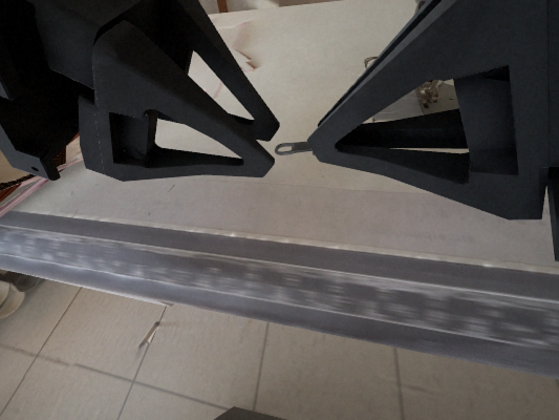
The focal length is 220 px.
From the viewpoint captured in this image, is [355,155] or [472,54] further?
[355,155]

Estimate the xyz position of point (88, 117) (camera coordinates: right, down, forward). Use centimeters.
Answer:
(-7.1, -3.4, 7.6)

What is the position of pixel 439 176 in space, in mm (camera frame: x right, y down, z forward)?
(54, -12, 80)

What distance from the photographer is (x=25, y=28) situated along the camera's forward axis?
0.196ft

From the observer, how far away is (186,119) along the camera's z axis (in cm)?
8.4

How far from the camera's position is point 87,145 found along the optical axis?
0.289ft

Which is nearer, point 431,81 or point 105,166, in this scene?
point 105,166

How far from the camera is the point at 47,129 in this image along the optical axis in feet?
0.281

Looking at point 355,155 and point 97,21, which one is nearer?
point 97,21

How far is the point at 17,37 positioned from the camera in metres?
0.060

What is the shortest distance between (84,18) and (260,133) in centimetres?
9.1

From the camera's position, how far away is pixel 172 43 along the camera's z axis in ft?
0.340

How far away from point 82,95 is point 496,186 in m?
0.134

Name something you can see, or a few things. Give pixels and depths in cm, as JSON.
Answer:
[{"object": "dark grey zipper slider", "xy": [303, 148], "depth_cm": 11.9}]

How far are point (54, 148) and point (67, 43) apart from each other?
2.24 inches

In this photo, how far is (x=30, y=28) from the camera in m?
0.060

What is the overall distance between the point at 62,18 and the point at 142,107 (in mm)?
27

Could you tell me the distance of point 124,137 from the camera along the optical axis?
3.60 inches
